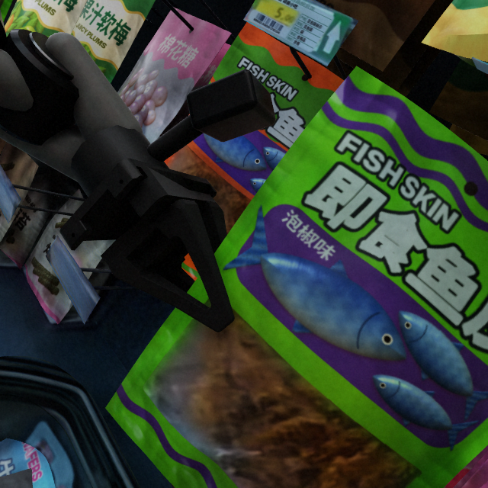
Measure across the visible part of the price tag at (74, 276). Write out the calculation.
Real span: about 3.1 cm
Edges: (61, 284), (83, 272)
Apparent span = sqrt((83 - 61)^2 + (284 - 272)^2) = 25 px
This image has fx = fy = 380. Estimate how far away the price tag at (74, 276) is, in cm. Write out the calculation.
Depth = focal length * real span / apparent span = 380 * 3.1 / 25 = 47.1 cm
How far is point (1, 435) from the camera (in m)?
0.413
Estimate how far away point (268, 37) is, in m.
0.382
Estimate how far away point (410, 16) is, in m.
0.369
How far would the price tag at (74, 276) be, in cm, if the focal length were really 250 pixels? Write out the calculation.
Depth = focal length * real span / apparent span = 250 * 3.1 / 25 = 31.0 cm
